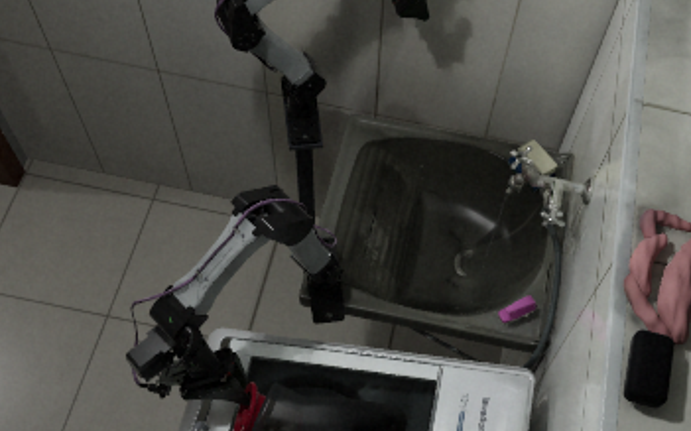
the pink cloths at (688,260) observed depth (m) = 1.25
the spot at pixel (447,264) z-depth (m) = 2.06
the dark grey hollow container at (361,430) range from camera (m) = 1.47
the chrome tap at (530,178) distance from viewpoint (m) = 1.67
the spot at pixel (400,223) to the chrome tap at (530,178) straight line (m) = 0.43
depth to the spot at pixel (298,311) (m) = 2.76
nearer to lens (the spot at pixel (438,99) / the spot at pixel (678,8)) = spot at pixel (678,8)
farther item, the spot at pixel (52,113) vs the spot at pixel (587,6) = spot at pixel (52,113)
